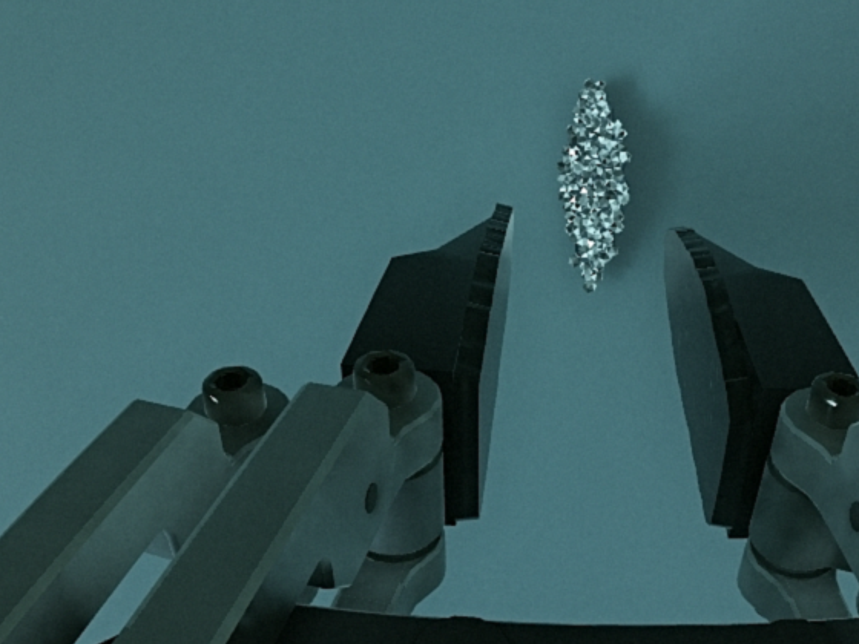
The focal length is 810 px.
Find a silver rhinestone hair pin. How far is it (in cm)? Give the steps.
Position in the image: (591, 209)
Endpoints: (585, 289), (599, 79)
Size in the image = √((599 - 585)² + (289 - 79)²) = 210 px
Physical size ≈ 4.3 cm
Distance from the camera = focal length · physical size / size in the image = 810 · 4.3 / 210 = 16.6 cm
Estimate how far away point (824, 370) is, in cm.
7.8
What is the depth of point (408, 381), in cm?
6.8
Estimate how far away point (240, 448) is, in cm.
6.2
